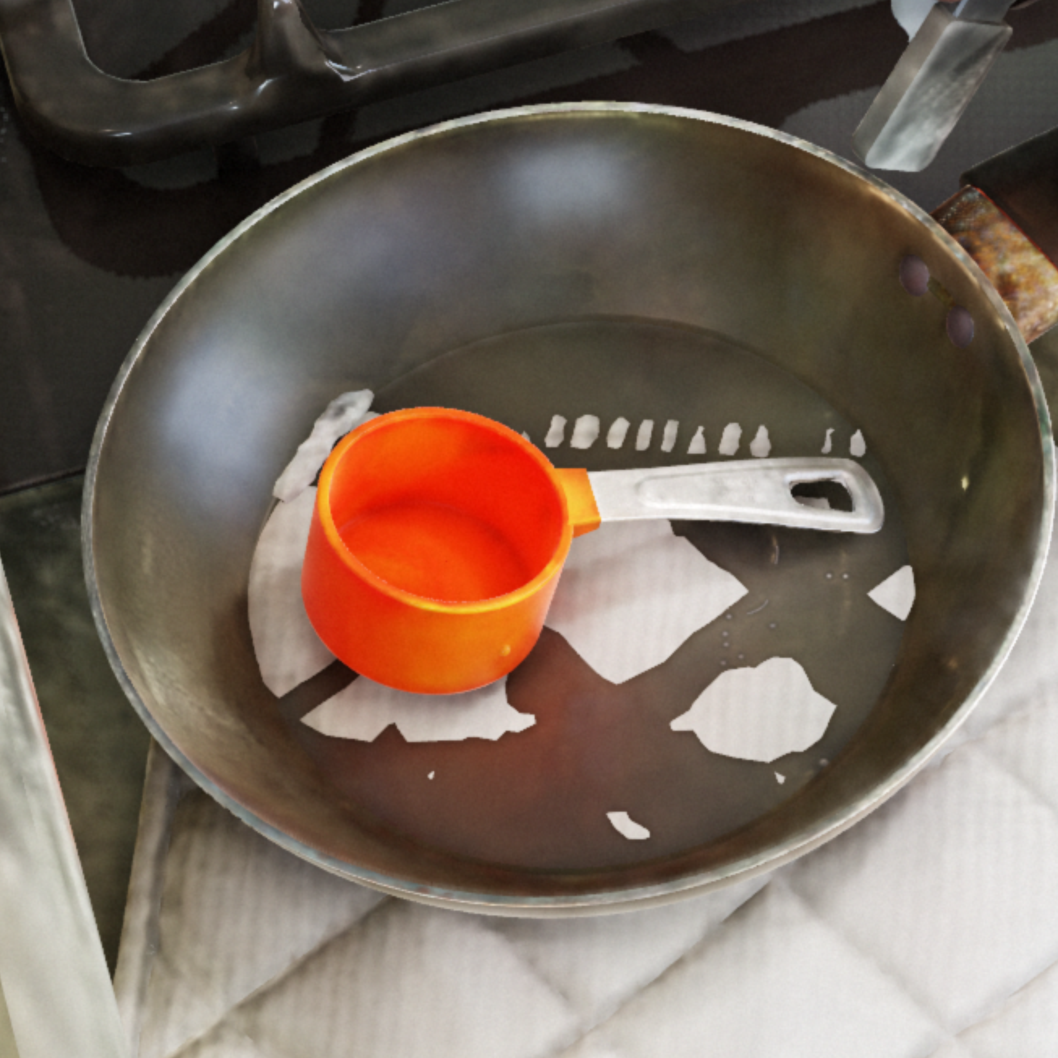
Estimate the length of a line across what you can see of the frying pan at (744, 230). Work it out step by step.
True size ≈ 20.2 cm
Opposite edges: (82, 553), (1054, 466)
Size in pixels = sqrt((1054 - 82)^2 + (553 - 466)^2) = 976 px
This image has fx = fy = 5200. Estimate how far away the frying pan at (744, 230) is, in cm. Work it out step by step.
Distance = focal length * true size / size in pixels = 5200 * 20.2 / 976 = 107.6 cm
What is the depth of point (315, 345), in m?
1.133
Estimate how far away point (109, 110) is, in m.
1.165
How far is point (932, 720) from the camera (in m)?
1.049
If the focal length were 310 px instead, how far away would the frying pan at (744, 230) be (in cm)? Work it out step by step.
Distance = focal length * true size / size in pixels = 310 * 20.2 / 976 = 6.4 cm
